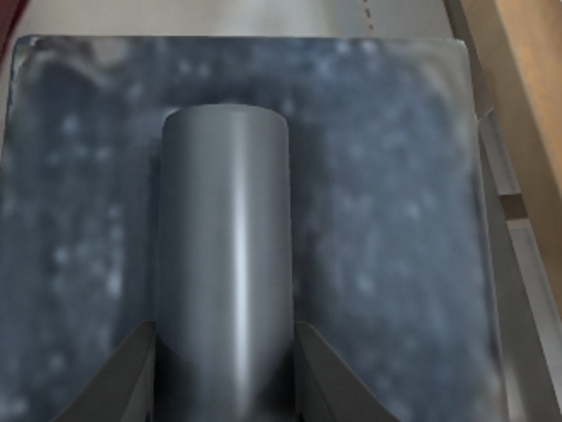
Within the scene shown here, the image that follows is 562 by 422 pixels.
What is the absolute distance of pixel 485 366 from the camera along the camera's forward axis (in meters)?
0.127

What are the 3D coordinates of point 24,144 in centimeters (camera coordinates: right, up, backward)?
(-5.2, 1.4, -12.3)

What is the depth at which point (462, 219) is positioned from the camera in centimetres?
13.1

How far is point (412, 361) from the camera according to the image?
0.126m

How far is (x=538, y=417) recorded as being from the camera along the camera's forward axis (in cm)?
24.5

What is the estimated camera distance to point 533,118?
16.2cm

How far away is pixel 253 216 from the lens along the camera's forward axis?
102 millimetres

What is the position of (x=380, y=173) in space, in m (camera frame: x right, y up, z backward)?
(0.019, 0.008, -0.131)

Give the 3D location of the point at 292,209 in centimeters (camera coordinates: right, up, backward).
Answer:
(0.2, 0.1, -12.8)

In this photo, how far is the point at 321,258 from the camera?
0.127 meters

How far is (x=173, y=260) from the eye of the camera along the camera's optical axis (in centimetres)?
10.2

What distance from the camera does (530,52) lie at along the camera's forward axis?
0.545ft

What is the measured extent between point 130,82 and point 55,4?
165 mm

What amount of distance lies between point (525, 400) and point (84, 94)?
194 mm
